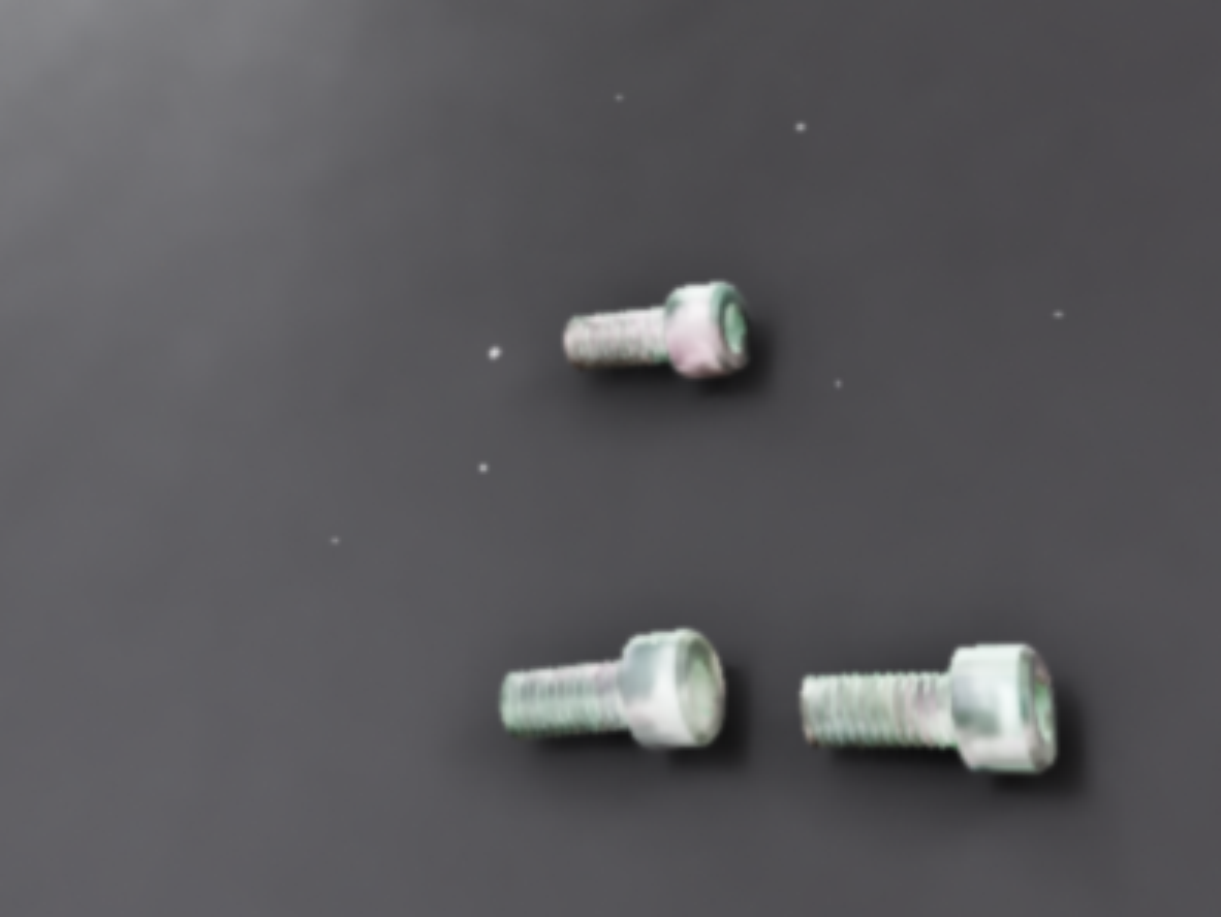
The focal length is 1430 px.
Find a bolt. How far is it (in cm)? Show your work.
Position in the image: (1021, 726)
Opposite edges: (802, 707), (1053, 707)
Apparent size = 1053 - 802 = 251 px
Real size ~ 2.5 cm
Distance from the camera = focal length * real size / apparent size = 1430 * 2.5 / 251 = 14.2 cm
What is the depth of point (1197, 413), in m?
0.168
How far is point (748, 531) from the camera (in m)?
0.178
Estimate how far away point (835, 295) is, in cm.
19.8
